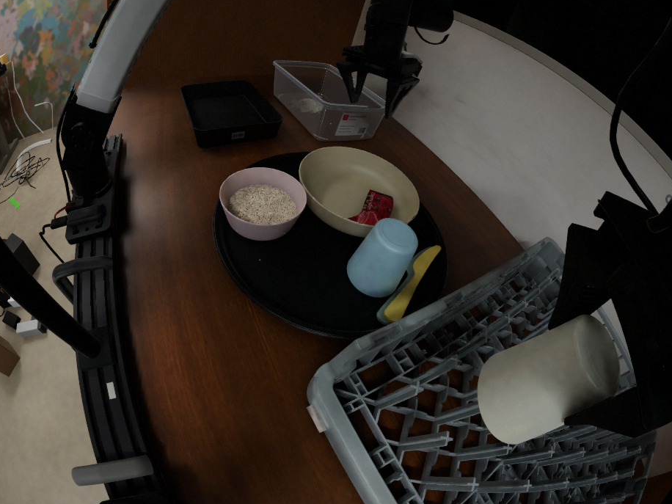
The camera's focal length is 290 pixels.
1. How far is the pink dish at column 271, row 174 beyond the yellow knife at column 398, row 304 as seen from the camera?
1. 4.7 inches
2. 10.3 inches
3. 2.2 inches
3.
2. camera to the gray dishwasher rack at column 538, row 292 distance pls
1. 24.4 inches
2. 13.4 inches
2.
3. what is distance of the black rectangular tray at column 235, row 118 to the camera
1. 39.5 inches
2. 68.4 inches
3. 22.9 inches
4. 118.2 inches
3.
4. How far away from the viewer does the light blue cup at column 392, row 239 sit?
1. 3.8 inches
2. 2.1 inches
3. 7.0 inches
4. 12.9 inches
4.
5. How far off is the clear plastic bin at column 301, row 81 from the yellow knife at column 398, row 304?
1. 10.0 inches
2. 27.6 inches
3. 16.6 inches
2.
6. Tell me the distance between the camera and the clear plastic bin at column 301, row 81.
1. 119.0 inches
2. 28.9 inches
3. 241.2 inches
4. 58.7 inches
2.
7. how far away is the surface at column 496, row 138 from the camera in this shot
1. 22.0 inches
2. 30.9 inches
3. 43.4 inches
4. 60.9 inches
1.
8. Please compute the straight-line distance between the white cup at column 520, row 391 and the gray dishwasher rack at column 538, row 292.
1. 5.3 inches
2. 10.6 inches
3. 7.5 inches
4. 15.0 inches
2.
